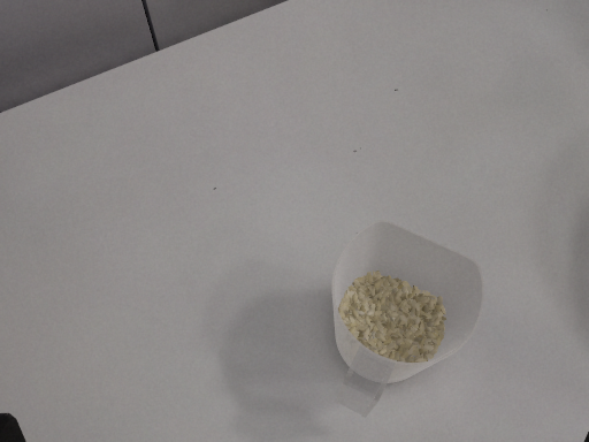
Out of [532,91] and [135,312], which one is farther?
[532,91]

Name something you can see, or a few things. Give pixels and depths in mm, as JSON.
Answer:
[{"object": "translucent container", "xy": [379, 319], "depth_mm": 321}]

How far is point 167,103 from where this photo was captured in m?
0.414

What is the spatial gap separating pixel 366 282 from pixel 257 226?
0.081 m

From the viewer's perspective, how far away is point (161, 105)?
413 mm

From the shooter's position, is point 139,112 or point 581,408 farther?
point 139,112

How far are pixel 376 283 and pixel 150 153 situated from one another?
174mm

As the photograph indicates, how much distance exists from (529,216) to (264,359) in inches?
7.38

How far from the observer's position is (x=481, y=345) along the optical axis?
0.343 meters

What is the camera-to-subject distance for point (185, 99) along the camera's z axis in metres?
0.416

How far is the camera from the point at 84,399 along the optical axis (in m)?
0.328

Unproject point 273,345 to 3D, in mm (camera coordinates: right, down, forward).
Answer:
(-12, 71, 342)

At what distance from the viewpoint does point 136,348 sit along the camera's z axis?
34.0 cm

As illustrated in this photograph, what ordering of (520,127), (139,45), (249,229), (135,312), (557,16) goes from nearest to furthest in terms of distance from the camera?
(135,312), (249,229), (520,127), (557,16), (139,45)

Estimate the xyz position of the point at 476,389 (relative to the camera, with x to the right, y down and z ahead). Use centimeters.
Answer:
(10.0, 9.3, 33.2)

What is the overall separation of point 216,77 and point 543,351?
274 millimetres

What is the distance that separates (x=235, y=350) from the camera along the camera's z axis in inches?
13.40

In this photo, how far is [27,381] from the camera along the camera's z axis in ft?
1.088
